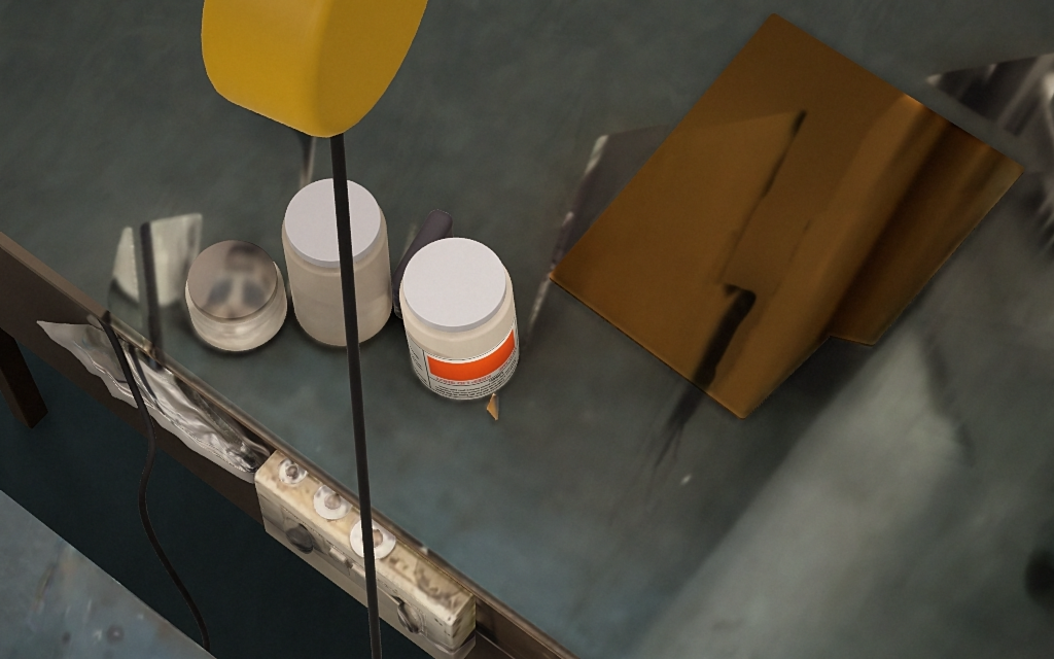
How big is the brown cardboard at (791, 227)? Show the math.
Actual span ≈ 26.1 cm
Edges: (675, 128), (897, 317)
Apparent span = √((897 − 675)² + (317 − 128)²) = 292 px
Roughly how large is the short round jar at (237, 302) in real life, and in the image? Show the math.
Actual span ≈ 9.3 cm
Edges: (221, 242), (250, 349)
Apparent span = √((250 − 221)² + (349 − 242)²) = 111 px
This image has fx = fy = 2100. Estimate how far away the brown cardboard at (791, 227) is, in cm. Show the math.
Distance from the camera = focal length × actual span / apparent span = 2100 × 26.1 / 292 = 187.7 cm
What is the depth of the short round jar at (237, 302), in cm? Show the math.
Distance from the camera = focal length × actual span / apparent span = 2100 × 9.3 / 111 = 175.9 cm
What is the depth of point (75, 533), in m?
2.496
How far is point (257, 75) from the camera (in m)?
0.631
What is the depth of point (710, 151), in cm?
186.1
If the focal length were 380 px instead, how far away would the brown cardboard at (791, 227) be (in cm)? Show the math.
Distance from the camera = focal length × actual span / apparent span = 380 × 26.1 / 292 = 34.0 cm
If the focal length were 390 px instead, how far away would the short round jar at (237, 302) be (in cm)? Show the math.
Distance from the camera = focal length × actual span / apparent span = 390 × 9.3 / 111 = 32.7 cm
